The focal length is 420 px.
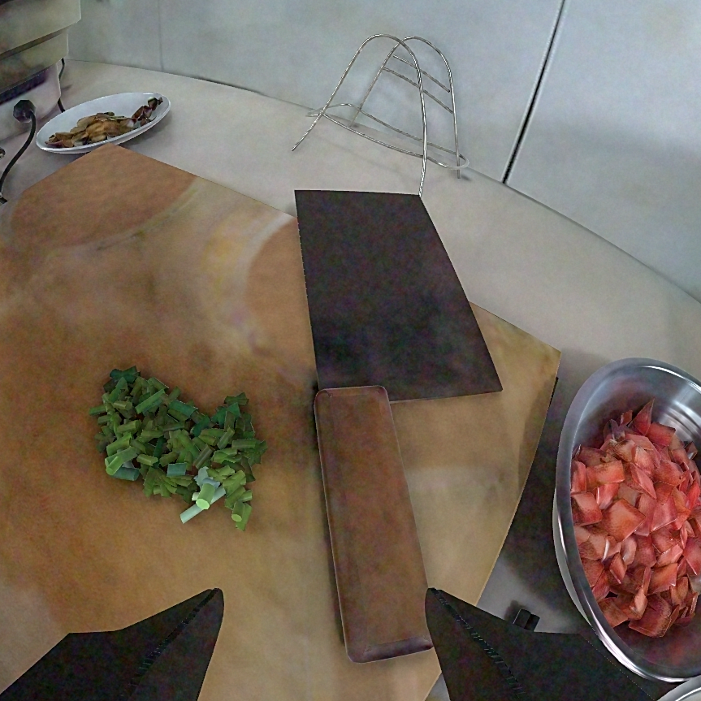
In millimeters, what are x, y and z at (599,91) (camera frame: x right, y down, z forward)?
(240, -238, 288)

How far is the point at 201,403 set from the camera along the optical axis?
7.18 inches

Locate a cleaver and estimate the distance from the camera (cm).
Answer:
(426, 342), 21.9 cm

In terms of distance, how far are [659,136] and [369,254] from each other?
31.8 centimetres

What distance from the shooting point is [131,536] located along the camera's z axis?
5.54 inches

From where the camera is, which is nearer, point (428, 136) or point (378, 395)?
point (378, 395)

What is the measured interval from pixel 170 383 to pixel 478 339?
164 mm

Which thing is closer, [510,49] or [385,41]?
[510,49]

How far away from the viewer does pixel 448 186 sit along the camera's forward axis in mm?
391

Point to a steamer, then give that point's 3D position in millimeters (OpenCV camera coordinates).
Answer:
(20, 36), at (-397, -379, 282)

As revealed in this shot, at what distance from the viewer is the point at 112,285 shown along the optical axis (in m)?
0.217

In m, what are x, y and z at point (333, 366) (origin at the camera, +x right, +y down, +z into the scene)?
(-0.008, 0.008, 0.202)

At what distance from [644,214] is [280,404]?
1.328 ft

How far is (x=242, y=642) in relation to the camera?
12.5 centimetres

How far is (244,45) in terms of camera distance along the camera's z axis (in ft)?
1.482

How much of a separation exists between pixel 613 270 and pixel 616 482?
0.844 feet

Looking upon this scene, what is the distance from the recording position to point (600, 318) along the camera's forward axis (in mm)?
304

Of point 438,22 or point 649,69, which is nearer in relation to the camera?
point 649,69

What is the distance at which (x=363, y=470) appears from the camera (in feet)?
0.506
